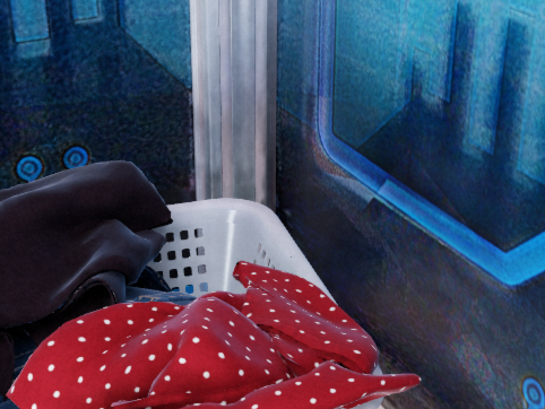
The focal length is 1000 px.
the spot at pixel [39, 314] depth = 56.2 centimeters
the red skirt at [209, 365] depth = 46.5 centimeters
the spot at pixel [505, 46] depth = 54.4 centimeters
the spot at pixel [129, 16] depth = 72.9 centimeters
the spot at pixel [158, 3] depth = 73.7 centimeters
